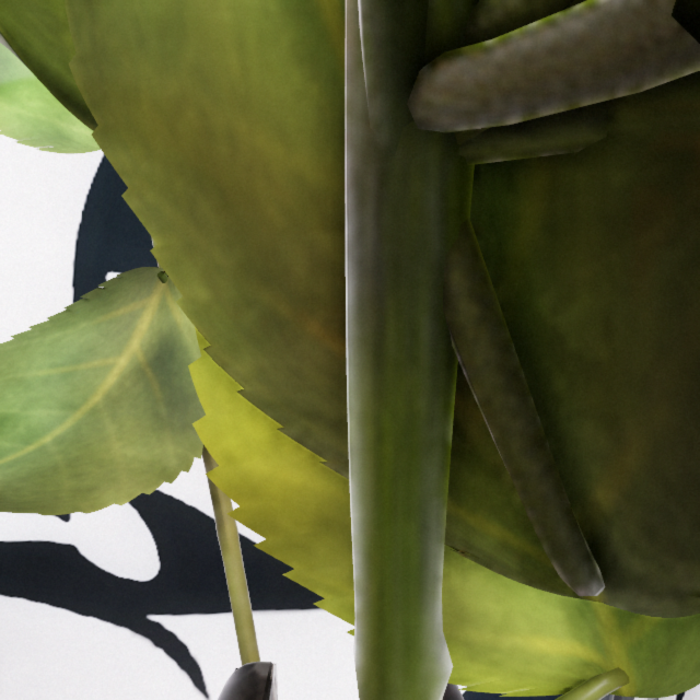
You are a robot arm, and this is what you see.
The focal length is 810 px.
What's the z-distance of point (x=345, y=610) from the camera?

7.0 centimeters

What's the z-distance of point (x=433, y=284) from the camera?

3.1 centimeters

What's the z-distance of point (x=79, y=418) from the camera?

14.4 centimeters

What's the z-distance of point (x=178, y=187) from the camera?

4.6 centimeters

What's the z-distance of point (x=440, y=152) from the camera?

2.8 centimeters

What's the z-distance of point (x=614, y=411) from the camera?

3.3 centimeters

